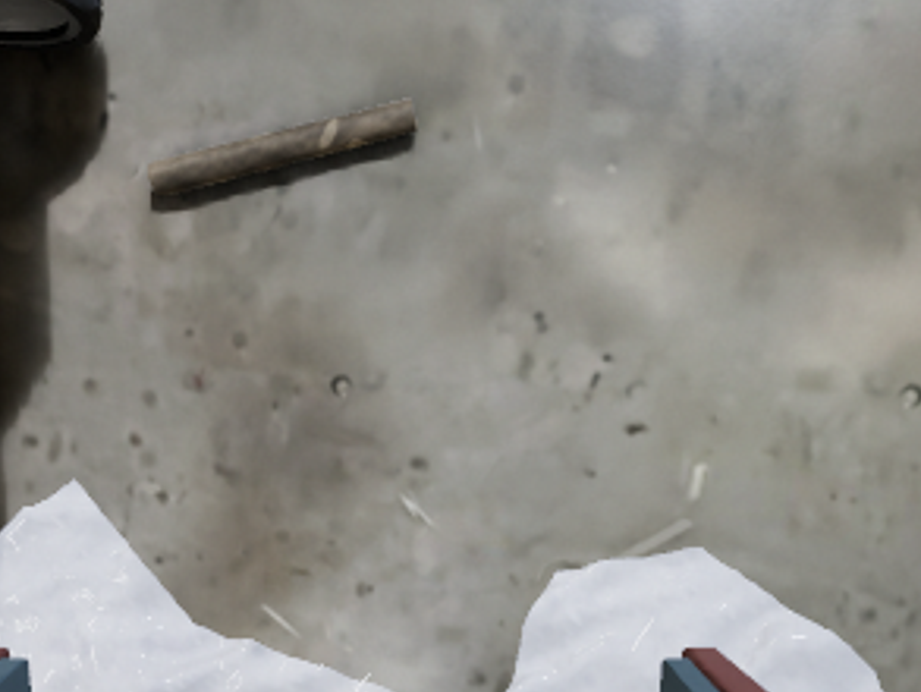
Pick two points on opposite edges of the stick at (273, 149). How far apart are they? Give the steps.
Physical size ≈ 18.8 cm
Edge pixels: (150, 180), (414, 114)
Size in the image = sqrt((414 - 150)^2 + (180 - 114)^2) = 272 px
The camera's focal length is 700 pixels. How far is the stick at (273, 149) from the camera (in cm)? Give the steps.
Depth = focal length * physical size / size in the image = 700 * 18.8 / 272 = 48.4 cm
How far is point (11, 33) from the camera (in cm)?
47.1
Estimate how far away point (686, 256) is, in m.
0.483
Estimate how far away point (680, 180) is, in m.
0.475
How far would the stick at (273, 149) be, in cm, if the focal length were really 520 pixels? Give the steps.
Depth = focal length * physical size / size in the image = 520 * 18.8 / 272 = 35.9 cm
